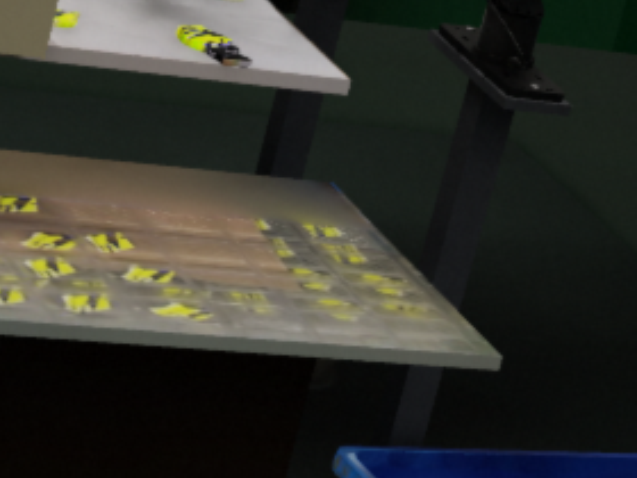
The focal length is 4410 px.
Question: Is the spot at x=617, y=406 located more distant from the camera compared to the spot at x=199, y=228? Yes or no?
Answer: Yes

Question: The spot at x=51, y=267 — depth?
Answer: It's 431 cm away.

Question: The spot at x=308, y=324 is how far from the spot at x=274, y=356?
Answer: I get 10 cm.

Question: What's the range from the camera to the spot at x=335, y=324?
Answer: Estimated at 436 cm.

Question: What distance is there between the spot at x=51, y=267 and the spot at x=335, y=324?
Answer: Somewhere around 29 cm.

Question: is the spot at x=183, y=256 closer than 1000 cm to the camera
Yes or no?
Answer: Yes

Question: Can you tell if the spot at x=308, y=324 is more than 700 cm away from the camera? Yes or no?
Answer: No

